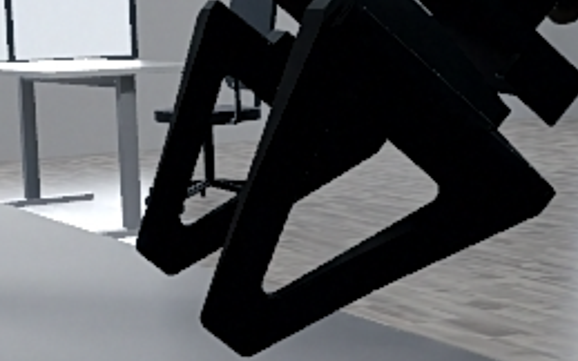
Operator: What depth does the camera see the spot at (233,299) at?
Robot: approx. 0.312 metres
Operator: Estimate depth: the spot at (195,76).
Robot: approx. 0.410 metres
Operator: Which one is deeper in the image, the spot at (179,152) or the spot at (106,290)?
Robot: the spot at (106,290)
